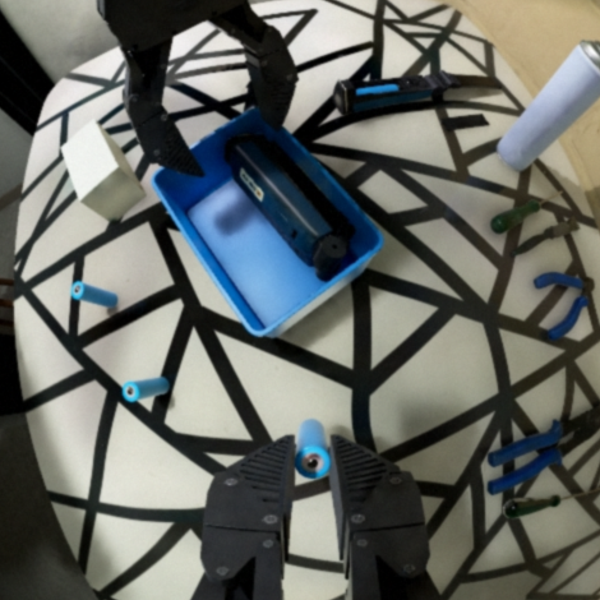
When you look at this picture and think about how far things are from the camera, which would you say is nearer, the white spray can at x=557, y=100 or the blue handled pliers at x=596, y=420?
the white spray can
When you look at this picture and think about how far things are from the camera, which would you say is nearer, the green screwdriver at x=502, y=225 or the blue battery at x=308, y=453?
the blue battery
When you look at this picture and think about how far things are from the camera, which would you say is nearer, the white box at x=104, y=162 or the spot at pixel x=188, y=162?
the spot at pixel x=188, y=162
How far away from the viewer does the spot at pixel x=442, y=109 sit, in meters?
~0.360 meters
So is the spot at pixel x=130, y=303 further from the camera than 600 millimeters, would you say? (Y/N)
N
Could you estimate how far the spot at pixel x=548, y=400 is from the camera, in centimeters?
~29.4 centimeters
